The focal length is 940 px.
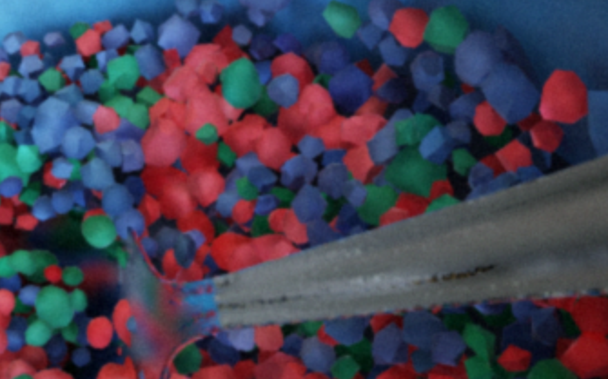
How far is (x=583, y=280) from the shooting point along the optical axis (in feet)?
0.26

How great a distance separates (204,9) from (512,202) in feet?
0.24

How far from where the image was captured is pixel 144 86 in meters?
0.15

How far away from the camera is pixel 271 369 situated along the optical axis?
0.418 ft

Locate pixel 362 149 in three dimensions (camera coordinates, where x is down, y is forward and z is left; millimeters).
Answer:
(-6, 132, -8)

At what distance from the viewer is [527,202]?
0.271 feet

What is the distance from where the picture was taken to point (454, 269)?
0.09 m

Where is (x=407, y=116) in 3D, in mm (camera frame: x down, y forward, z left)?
(-10, 129, -14)

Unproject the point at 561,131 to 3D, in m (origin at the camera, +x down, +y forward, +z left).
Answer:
(-0.007, 0.112, -0.029)

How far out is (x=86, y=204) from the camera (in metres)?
0.14

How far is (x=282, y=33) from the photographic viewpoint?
14.7 cm

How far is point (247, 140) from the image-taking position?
0.465ft

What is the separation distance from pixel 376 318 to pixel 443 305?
30 millimetres

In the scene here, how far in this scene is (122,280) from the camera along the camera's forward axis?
5.47 inches
